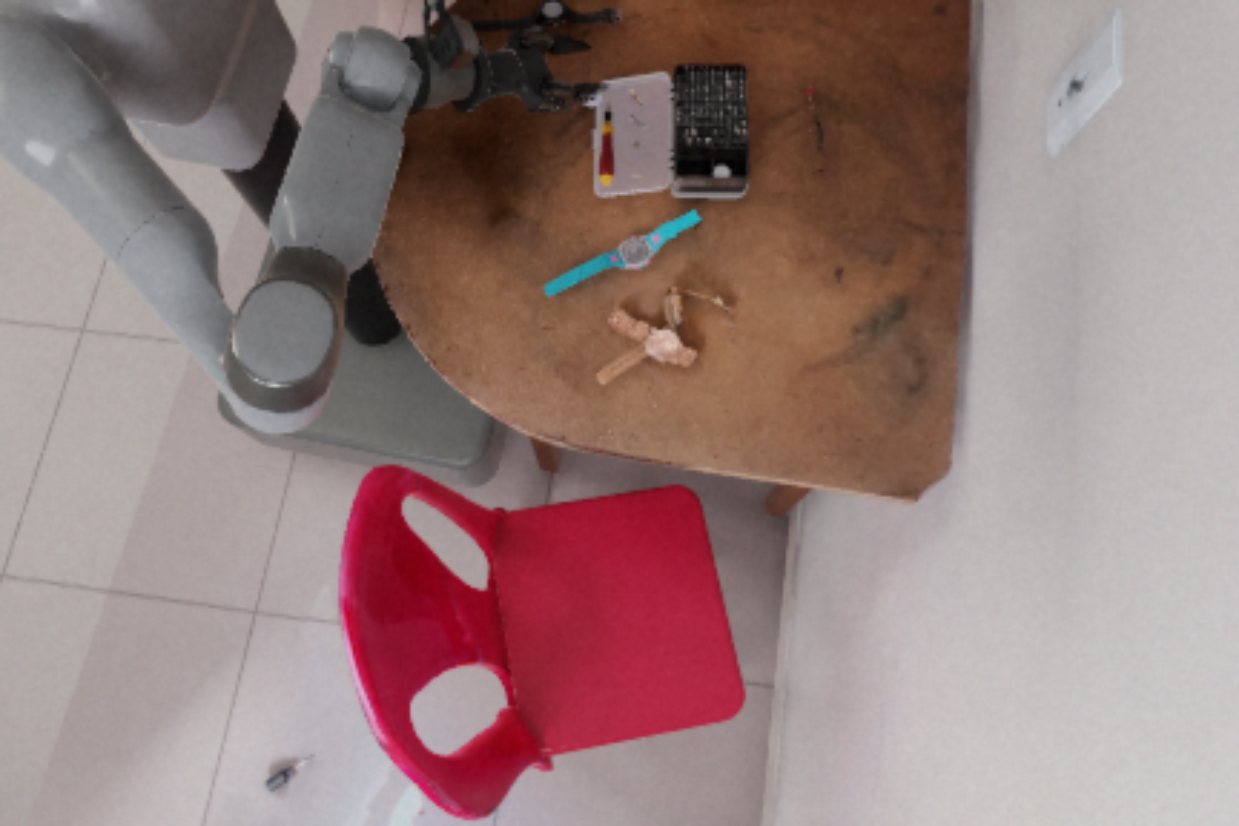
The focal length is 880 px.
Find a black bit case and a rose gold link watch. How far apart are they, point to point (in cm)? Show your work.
Black bit case: pixel (701, 110), depth ~ 108.5 cm
Rose gold link watch: pixel (658, 339), depth ~ 102.6 cm
Offset across the image ~ 29.4 cm
Depth offset = 108.5 - 102.6 = 5.9 cm
Distance = sqrt(offset across the image**2 + depth offset**2) = sqrt(29.4**2 + 5.9**2) = 30.0 cm
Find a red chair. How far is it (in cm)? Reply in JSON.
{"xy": [603, 606], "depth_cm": 148.9}
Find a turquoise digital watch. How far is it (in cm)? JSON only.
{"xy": [589, 268], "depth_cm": 106.1}
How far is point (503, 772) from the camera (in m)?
1.260
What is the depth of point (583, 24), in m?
1.182
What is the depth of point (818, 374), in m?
1.029
